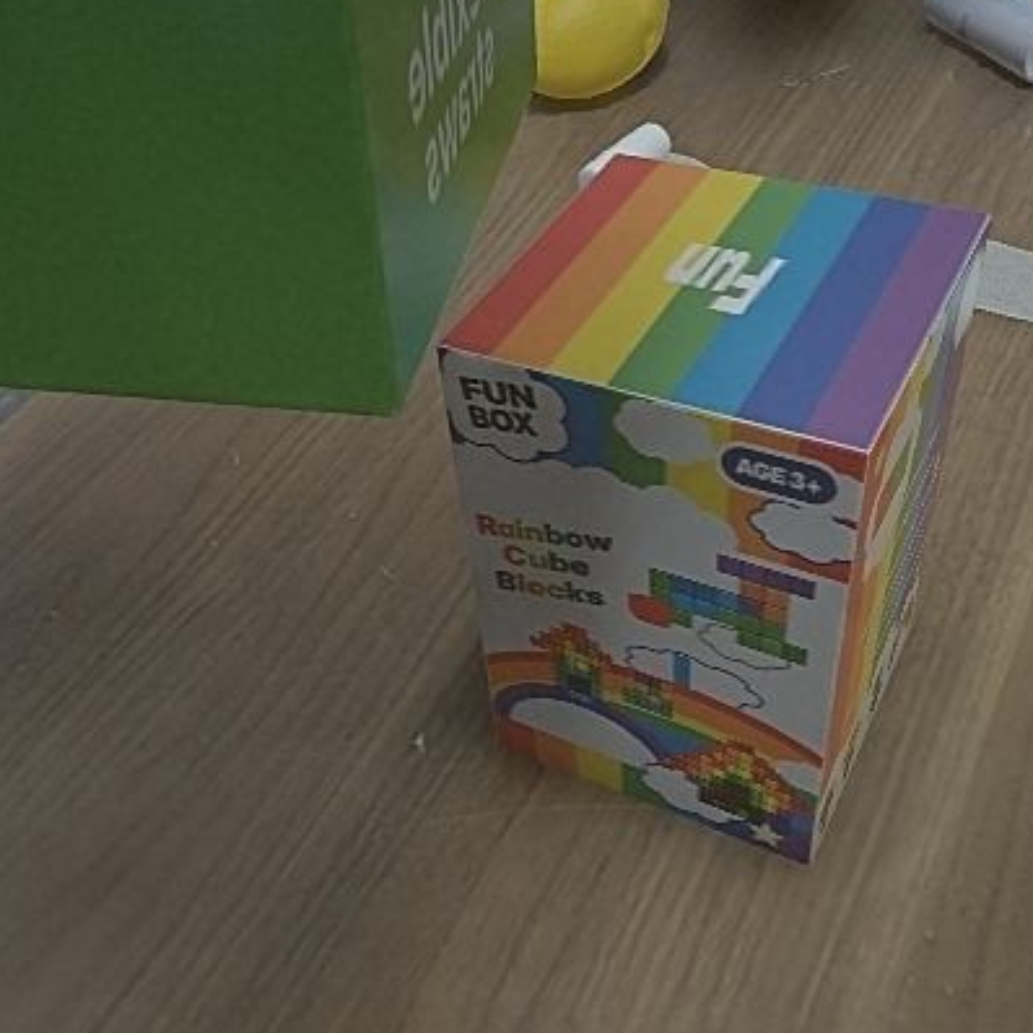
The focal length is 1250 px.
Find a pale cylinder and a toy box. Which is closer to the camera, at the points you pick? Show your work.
Pale cylinder: at (1000, 32), depth ≈ 56.3 cm
Toy box: at (655, 377), depth ≈ 22.7 cm
Compare the depths: 22.7 < 56.3
Answer: toy box
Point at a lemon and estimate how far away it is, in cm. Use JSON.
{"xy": [587, 22], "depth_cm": 55.8}
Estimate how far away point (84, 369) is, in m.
0.13
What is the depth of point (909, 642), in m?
0.34
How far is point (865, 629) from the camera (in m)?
0.26
